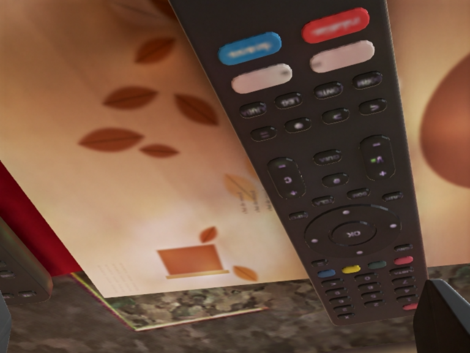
In the left-right direction, pixel (404,274) is displaced from the claw by 8cm right.
Relative to the jaws, the side-to-side position of pixel (348,101) is 4cm right.
The remaining forward travel before the fingers are even with pixel (348,101) is 6cm.
In this image, the depth of pixel (228,150) is roughly 19cm.
